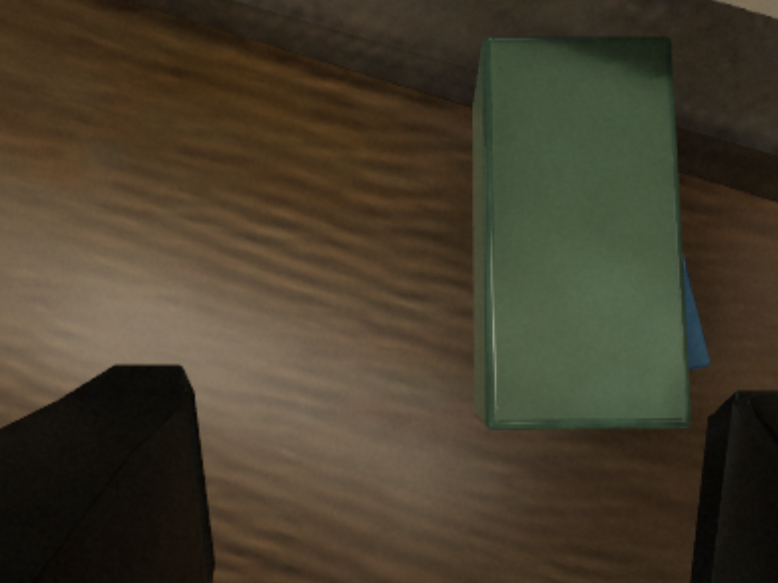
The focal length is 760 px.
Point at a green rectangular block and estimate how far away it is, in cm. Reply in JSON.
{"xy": [561, 214], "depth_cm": 11.5}
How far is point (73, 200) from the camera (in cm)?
17.7
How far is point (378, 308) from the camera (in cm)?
17.3
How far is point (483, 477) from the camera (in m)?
0.167
